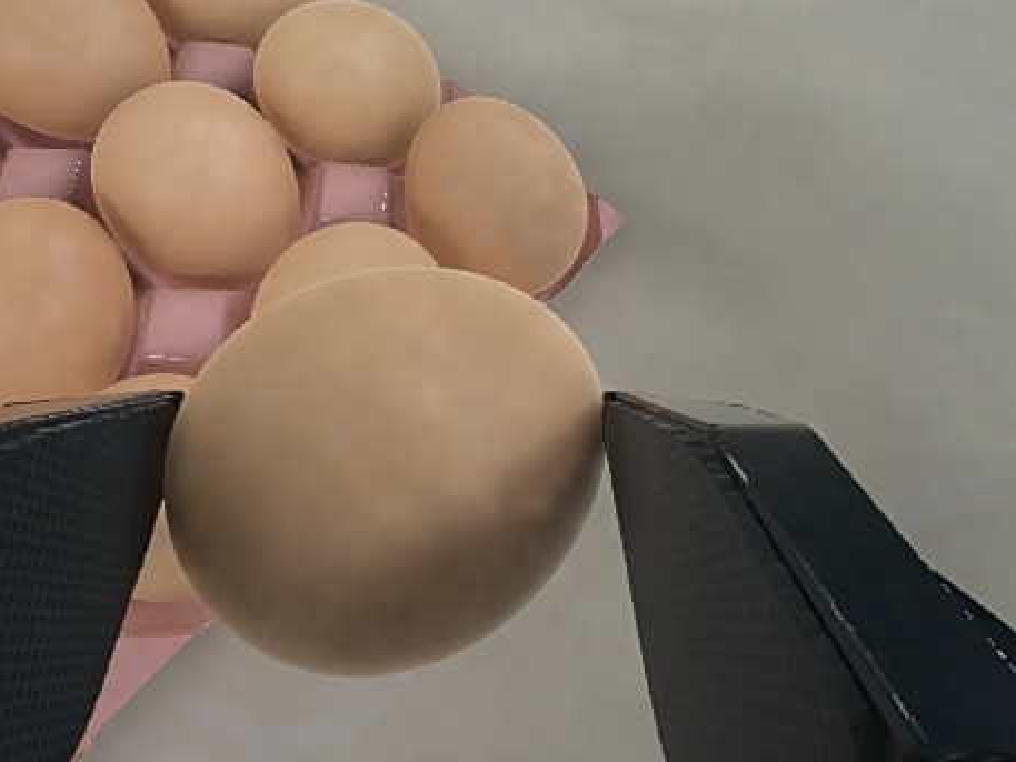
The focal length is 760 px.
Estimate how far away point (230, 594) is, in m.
0.066
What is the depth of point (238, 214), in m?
0.159
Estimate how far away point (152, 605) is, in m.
0.154
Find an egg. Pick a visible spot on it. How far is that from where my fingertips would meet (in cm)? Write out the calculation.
Where the fingertips would meet: at (393, 410), depth ~ 8.4 cm
Egg: at (339, 485), depth ~ 6.2 cm
Forward = object depth - fingertip depth = 6.2 - 8.4 = -2.2 cm
Right of the fingertips ~ -0.3 cm
Down from the fingertips ~ 0.4 cm
Total distance = sqrt(forward**2 + right**2 + down**2) = sqrt((-2.2)**2 + (-0.3)**2 + 0.4**2) = 2.3 cm
